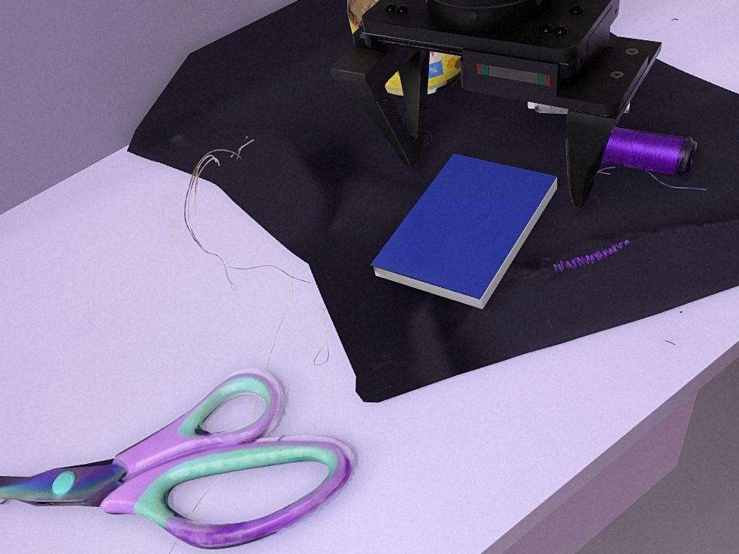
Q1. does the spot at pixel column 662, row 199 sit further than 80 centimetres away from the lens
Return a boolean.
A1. false

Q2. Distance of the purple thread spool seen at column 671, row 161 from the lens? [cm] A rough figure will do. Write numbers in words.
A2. thirty-nine centimetres

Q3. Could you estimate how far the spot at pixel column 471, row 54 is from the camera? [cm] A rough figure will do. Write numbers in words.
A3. thirty-two centimetres

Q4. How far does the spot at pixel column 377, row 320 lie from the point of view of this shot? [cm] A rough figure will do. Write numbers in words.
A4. thirty-seven centimetres

